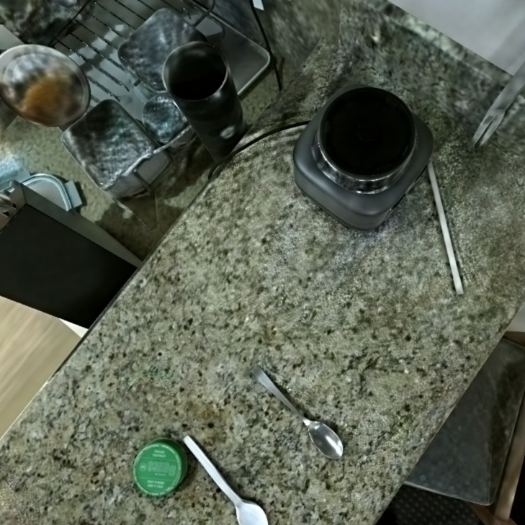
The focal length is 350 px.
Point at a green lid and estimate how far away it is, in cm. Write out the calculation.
Location: (150, 473)
Opposite edges: (141, 448), (178, 485)
Span in the image = sqrt((178 - 141)**2 + (485 - 448)**2) = 52 px
Actual span ~ 7.1 cm
Depth = focal length * actual span / span in the image = 350 * 7.1 / 52 = 47.8 cm
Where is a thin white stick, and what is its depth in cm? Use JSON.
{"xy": [433, 183], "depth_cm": 53.7}
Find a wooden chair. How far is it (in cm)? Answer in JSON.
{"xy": [464, 445], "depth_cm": 78.8}
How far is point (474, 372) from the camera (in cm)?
50.3
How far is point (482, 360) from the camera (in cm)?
50.5
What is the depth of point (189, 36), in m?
0.61
